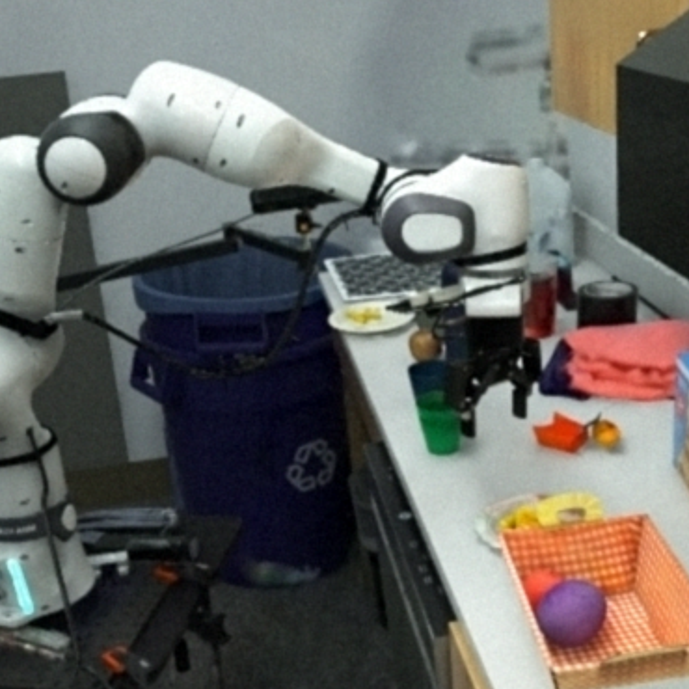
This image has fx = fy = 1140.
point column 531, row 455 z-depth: 6 feet
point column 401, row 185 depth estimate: 5 feet
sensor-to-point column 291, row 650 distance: 9 feet
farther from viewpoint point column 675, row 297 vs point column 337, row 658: Point column 337, row 658
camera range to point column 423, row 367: 6 feet
